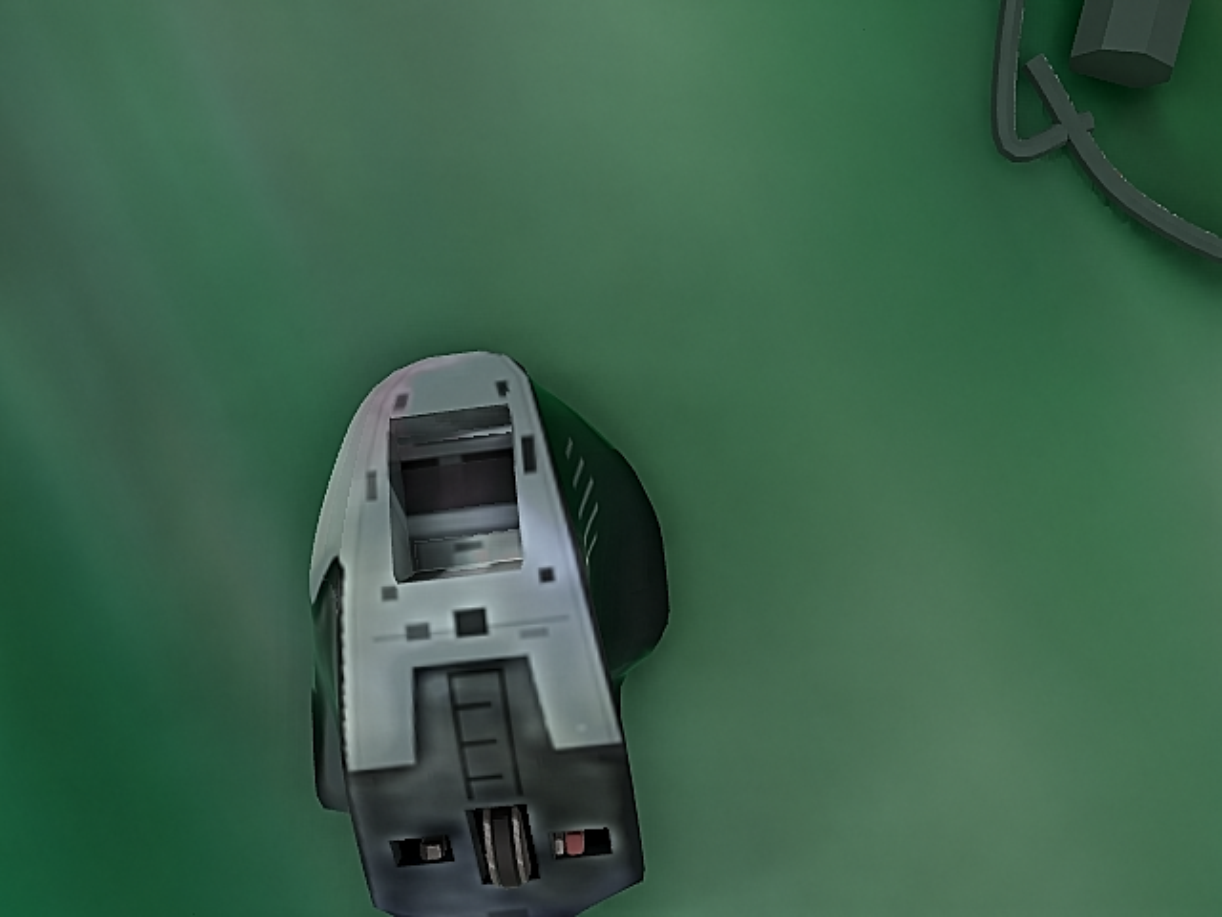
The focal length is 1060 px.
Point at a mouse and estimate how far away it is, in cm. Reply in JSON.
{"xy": [424, 671], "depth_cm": 18.7}
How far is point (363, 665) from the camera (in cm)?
18.8
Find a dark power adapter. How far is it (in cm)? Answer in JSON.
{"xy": [1007, 48], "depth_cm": 23.2}
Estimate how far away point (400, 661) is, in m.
0.187
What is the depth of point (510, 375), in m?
0.208
